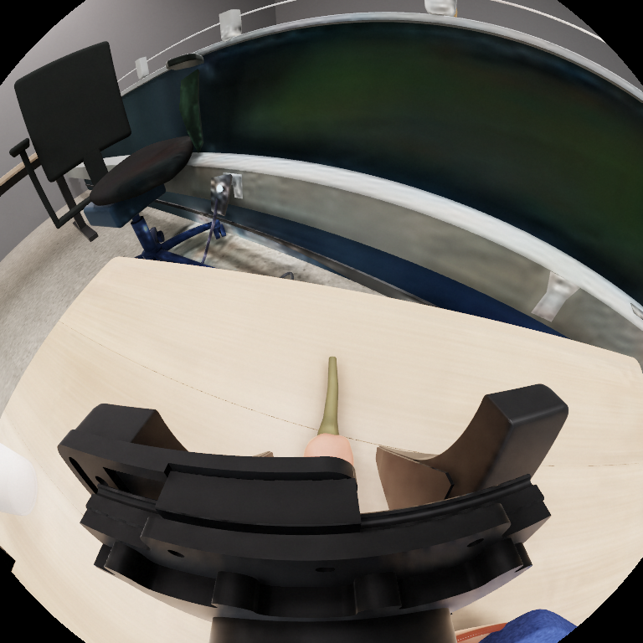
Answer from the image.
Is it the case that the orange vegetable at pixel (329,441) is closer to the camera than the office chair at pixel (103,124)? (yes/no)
Yes
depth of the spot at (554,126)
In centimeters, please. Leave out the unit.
28.8
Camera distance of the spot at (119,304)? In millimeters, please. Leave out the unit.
273
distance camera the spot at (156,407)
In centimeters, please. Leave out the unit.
19.4
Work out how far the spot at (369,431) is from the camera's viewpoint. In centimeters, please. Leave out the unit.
18.3
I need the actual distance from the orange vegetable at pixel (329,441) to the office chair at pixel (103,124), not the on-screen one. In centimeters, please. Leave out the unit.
127.3
